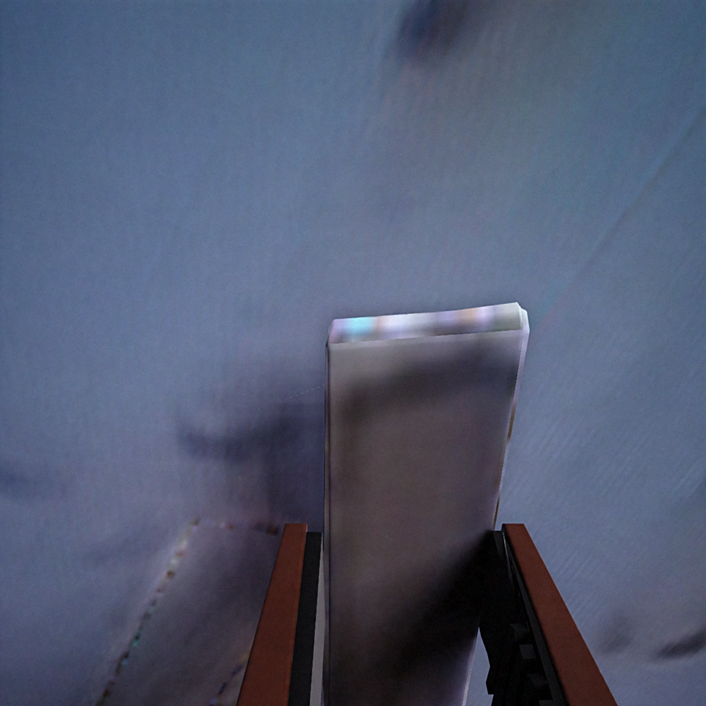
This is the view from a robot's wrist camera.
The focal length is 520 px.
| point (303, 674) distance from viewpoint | 7 cm. |
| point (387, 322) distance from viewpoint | 8 cm. |
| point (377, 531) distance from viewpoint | 10 cm. |
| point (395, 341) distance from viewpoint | 8 cm. |
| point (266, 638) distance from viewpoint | 8 cm. |
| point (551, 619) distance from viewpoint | 8 cm. |
